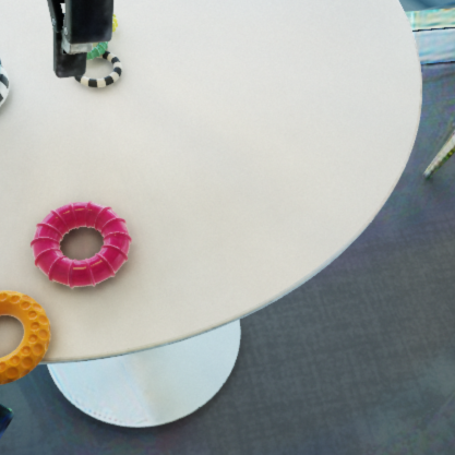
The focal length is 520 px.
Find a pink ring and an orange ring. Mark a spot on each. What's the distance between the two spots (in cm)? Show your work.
Pink ring: pixel (49, 249), depth: about 49.2 cm
Orange ring: pixel (25, 354), depth: about 45.1 cm
Gap in the image plane: about 9.4 cm
Depth gap = 49.2 - 45.1 = 4.1 cm
Total distance = sqrt(gap in the image plane^2 + depth gap^2) = sqrt(9.4^2 + 4.1^2) = 10.3 cm
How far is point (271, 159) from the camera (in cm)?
59.9
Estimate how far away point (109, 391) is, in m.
1.508
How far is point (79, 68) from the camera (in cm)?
37.1
